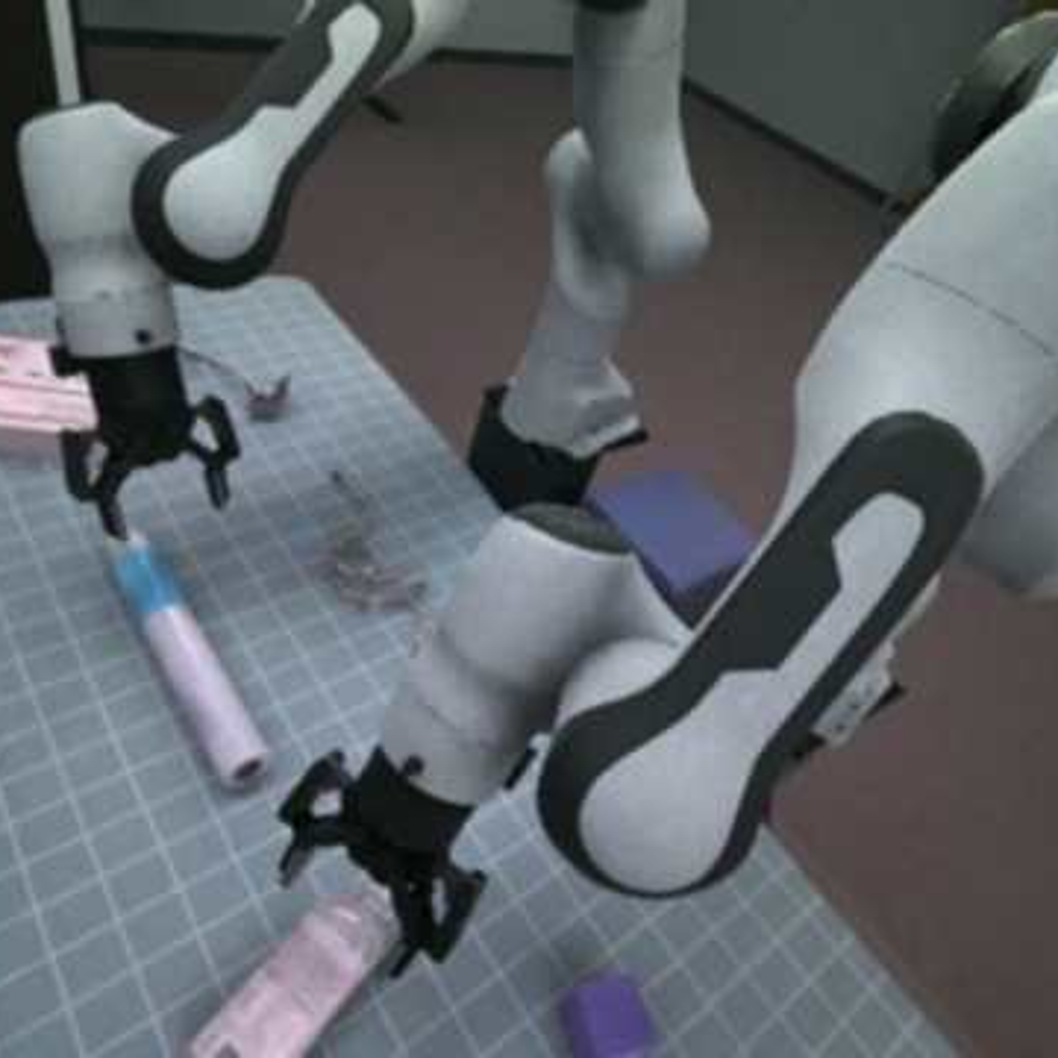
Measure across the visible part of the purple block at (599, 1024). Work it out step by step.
Actual size ≈ 6.4 cm
Edge pixels: (567, 1035), (645, 1009)
Size in pixels = sqrt((645 - 567)^2 + (1035 - 1009)^2) = 82 px
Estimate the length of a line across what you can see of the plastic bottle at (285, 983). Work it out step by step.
Actual size ≈ 6.4 cm
Edge pixels: (261, 961), (328, 1021)
Size in pixels = sqrt((328 - 261)^2 + (1021 - 961)^2) = 90 px
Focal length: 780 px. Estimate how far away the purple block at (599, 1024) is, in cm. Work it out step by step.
Distance = focal length * actual size / size in pixels = 780 * 6.4 / 82 = 60.9 cm
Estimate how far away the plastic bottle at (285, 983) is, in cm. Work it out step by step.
Distance = focal length * actual size / size in pixels = 780 * 6.4 / 90 = 55.5 cm
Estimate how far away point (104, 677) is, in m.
0.742
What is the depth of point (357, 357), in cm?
119.4
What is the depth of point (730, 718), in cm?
33.4
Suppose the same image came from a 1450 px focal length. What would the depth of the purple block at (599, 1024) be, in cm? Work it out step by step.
Distance = focal length * actual size / size in pixels = 1450 * 6.4 / 82 = 113.2 cm
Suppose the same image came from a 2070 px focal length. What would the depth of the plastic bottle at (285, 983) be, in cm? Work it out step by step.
Distance = focal length * actual size / size in pixels = 2070 * 6.4 / 90 = 147.2 cm
